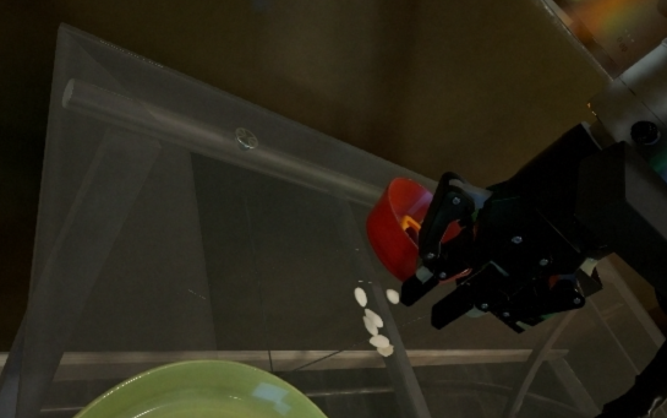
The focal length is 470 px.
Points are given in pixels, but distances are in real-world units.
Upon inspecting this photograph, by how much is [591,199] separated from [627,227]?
1.7 centimetres

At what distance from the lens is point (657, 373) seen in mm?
159

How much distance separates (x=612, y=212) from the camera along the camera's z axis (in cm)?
18.5

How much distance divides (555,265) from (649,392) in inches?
6.46

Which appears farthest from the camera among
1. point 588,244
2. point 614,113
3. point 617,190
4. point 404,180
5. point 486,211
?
point 404,180

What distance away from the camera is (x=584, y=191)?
199 millimetres

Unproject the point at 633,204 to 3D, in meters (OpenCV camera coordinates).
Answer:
(0.117, -0.002, 0.181)

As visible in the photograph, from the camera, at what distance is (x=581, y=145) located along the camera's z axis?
0.858 feet

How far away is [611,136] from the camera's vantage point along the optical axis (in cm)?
25.6

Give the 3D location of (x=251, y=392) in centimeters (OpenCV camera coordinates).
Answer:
(-4.6, 10.3, 26.6)

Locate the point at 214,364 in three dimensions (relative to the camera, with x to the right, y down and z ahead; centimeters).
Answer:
(-6.3, 8.2, 24.9)

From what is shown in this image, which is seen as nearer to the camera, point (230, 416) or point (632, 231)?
point (632, 231)

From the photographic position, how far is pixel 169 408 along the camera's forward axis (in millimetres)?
238

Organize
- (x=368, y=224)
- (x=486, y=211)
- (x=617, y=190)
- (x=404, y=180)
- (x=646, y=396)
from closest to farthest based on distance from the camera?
(x=646, y=396), (x=617, y=190), (x=486, y=211), (x=368, y=224), (x=404, y=180)

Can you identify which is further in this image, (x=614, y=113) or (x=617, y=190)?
(x=614, y=113)

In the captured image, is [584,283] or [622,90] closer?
[622,90]

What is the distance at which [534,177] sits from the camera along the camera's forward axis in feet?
0.919

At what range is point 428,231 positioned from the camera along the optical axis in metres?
0.310

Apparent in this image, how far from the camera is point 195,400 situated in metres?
0.248

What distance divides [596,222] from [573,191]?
7.5cm

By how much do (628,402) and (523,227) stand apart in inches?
6.20

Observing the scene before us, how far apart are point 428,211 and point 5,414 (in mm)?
441
